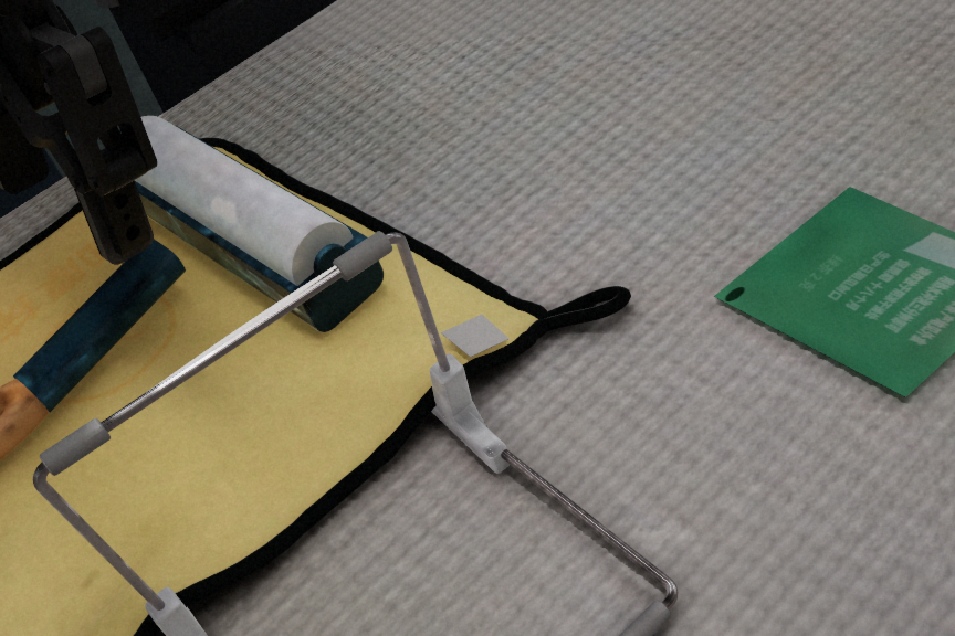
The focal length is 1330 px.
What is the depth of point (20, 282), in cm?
68.7
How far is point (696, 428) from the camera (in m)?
0.540
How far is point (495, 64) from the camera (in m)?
0.745
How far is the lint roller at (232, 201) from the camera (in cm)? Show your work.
Physical span ≈ 3.5 cm
Endpoints: (214, 232), (251, 170)
Apparent span = √((251 − 214)² + (232 − 170)²) = 72 px
Distance = focal length × physical span / apparent span = 1330 × 3.5 / 72 = 64.7 cm
